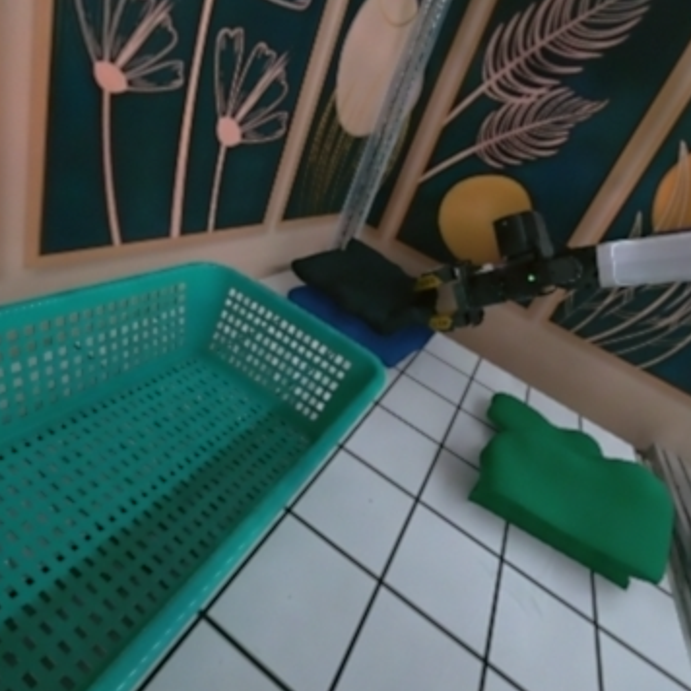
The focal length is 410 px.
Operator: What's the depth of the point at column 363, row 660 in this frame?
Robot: About 33.5 centimeters.
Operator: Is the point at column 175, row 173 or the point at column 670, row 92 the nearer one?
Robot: The point at column 175, row 173.
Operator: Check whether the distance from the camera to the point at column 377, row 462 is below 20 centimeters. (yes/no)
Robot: No.
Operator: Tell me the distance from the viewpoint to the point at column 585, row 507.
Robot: About 42.6 centimeters.
